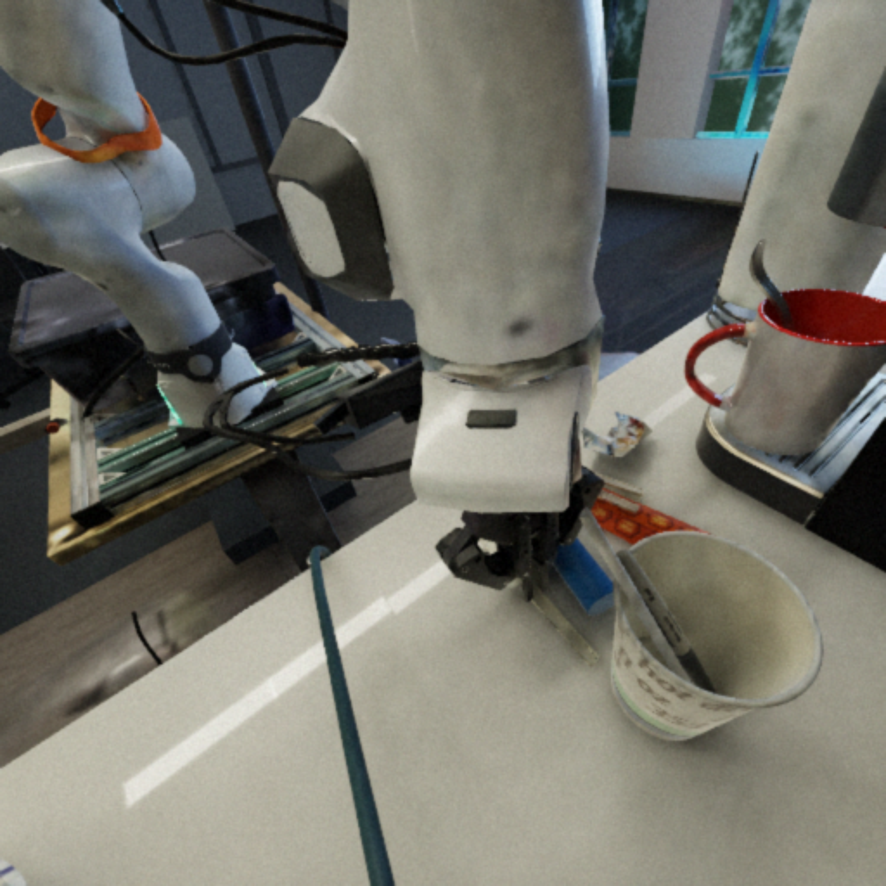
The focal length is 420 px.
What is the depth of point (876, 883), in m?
0.21
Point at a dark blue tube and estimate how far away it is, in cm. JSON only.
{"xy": [364, 817], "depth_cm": 17.3}
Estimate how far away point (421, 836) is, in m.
0.24
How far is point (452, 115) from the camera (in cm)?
12.8
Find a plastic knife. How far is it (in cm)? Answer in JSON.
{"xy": [575, 635], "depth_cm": 31.4}
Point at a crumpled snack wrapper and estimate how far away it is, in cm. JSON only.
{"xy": [632, 433], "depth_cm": 42.5}
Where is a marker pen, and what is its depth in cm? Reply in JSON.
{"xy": [667, 618], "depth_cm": 23.6}
